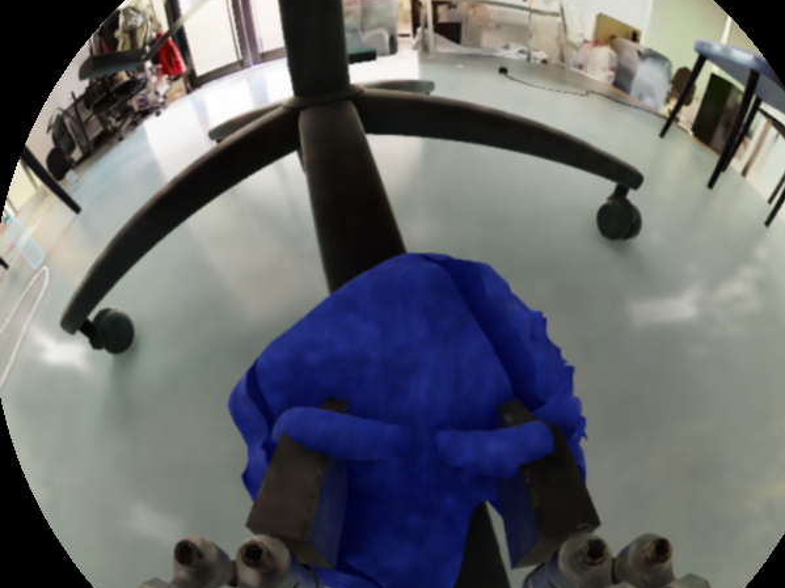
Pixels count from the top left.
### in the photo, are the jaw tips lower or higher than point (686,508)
higher

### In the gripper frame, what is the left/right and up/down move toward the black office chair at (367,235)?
2.4 centimeters to the left and 3.5 centimeters up

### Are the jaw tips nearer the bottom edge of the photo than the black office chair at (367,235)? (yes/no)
yes

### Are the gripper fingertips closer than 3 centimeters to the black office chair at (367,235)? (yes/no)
no

